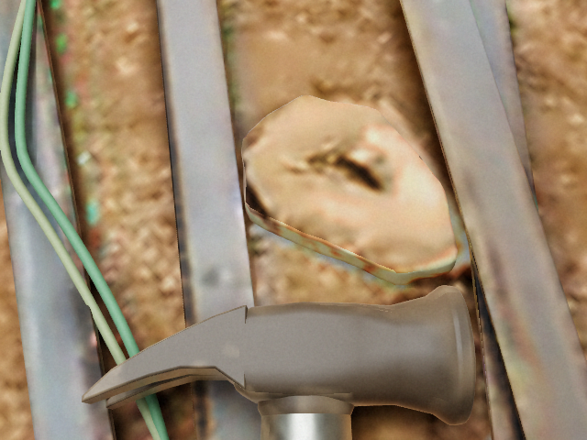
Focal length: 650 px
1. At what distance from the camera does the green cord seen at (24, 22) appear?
Approximately 192mm.
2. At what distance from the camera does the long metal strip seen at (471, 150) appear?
Approximately 172mm.
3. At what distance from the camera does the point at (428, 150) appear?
Approximately 187mm.
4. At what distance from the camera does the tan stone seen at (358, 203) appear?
Approximately 172mm.
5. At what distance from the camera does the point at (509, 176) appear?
Approximately 168mm.
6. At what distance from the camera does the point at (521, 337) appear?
Approximately 156mm.
